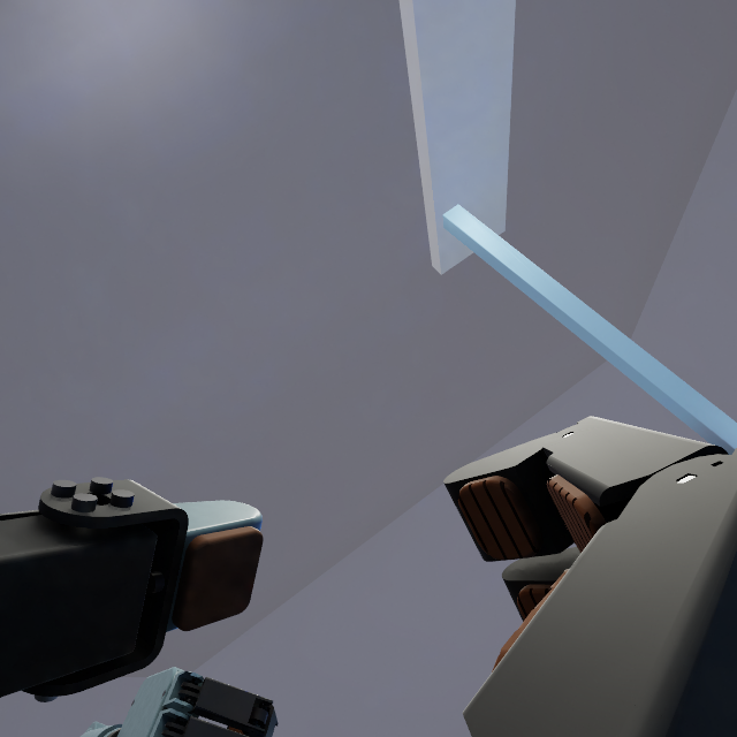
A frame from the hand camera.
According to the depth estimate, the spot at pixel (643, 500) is 73 millimeters from the camera.
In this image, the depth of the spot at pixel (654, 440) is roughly 91 millimeters.
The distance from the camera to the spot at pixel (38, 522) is 102 millimeters.
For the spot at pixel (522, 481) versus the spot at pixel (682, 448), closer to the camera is the spot at pixel (682, 448).
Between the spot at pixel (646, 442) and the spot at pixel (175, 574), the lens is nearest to the spot at pixel (646, 442).
